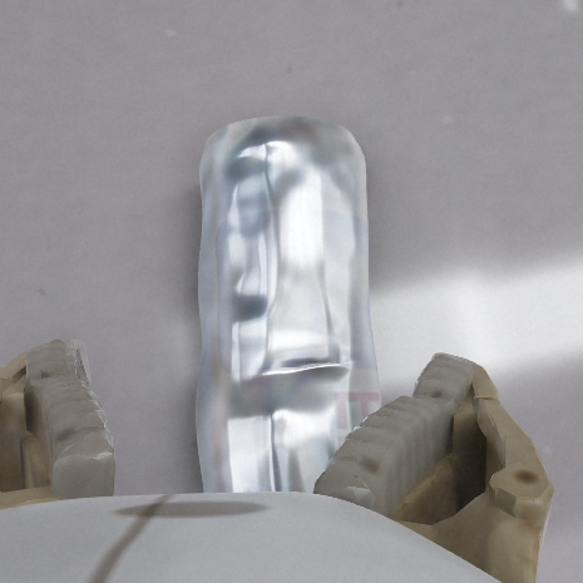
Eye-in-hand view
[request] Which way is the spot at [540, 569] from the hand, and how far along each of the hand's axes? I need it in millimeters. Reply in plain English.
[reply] To get to the spot at [540, 569]: 85 millimeters right, 69 millimeters down and 17 millimeters forward.
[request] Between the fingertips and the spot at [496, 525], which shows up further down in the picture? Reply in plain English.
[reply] The spot at [496, 525] is further down in the picture.
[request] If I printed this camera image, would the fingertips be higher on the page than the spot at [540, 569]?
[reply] Yep.
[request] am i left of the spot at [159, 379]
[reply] Nope
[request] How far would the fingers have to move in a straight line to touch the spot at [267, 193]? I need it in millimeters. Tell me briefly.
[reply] 52 millimeters from the fingertips.
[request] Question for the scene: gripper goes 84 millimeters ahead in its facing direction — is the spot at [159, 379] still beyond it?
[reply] Nope
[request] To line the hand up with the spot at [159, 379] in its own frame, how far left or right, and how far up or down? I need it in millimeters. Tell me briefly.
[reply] Shift 38 millimeters left and 15 millimeters down.
